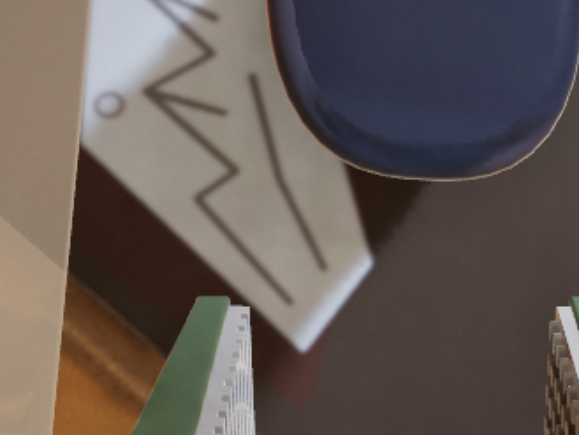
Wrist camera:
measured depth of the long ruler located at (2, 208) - 27 cm
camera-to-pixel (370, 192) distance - 26 cm
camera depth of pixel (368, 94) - 19 cm
